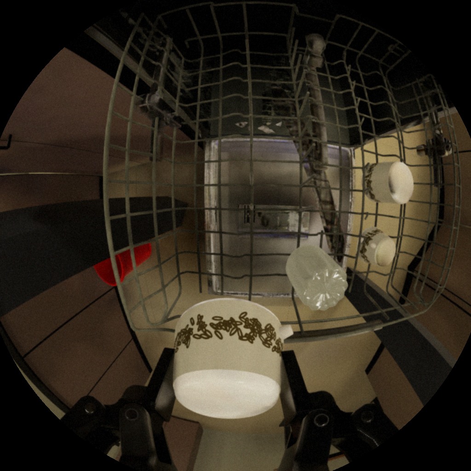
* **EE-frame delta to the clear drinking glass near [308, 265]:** right: 9.4 cm, up: 0.6 cm, forward: 12.3 cm
